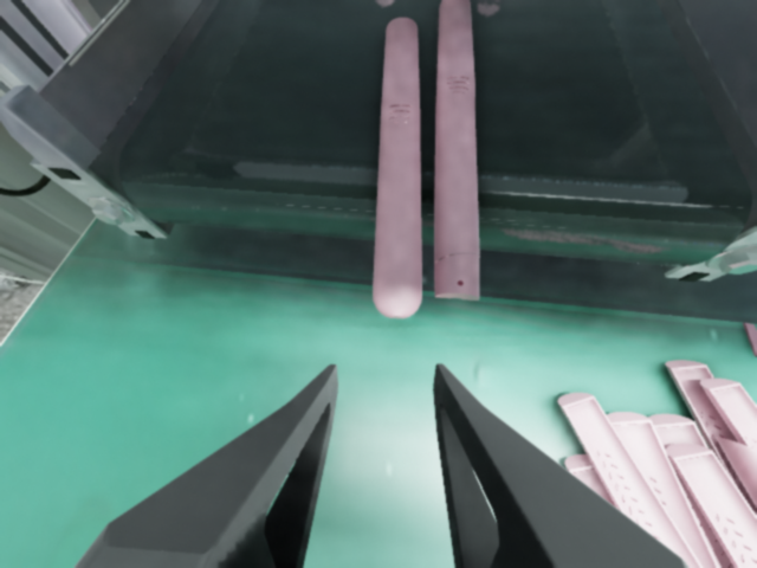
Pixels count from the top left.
Am I closer to the pink trough at (709,488) or to the surface at (654,250)? Reply in plain English.
Answer: Of the pink trough at (709,488) and the surface at (654,250), the fingers are closer to the surface at (654,250).
Is the surface at (379,279) beyond where the jaws end up after a 3 centimeters advance along their pointing direction?
Answer: yes
Determine the axial distance between the fingertips and the surface at (719,469). I need it in cm. Reply in plain English.
Answer: For the fingertips to be even with the surface at (719,469), the arm must advance 3.3 centimeters.
Sideways adjustment for the surface at (719,469)? I need it in cm. Reply in plain English.
Answer: In the left-right direction, the surface at (719,469) is displaced from the claw by 22.0 centimeters to the right.
I'd like to know the vertical offset, gripper frame, from my fingers' line to the surface at (379,279). I need it in cm. Reply in plain English.
Answer: For the arm to point straight at the surface at (379,279), its up/down shift in the gripper's own frame is 2.6 centimeters up.
